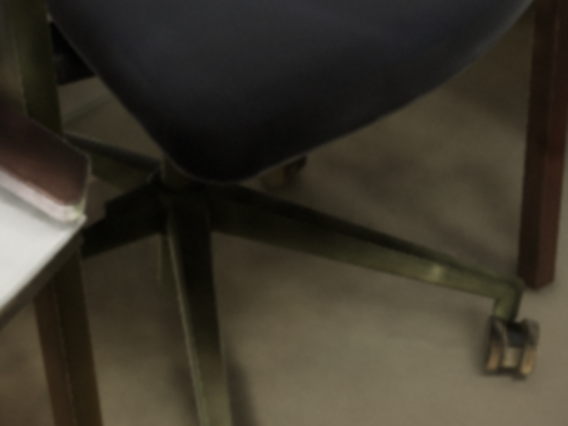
The surface at 503,66 vs the surface at 141,224, which is nearer the lens?
The surface at 141,224, it seems.
What depth would a depth sensor at the camera report for the surface at 554,117?
It's about 140 cm away.
Estimate the real-world distance between the surface at 503,66 and the surface at 141,224.
It comes to 80 cm.
Estimate the real-world distance between the surface at 554,117 and the surface at 232,408.
Best guess: 46 cm.
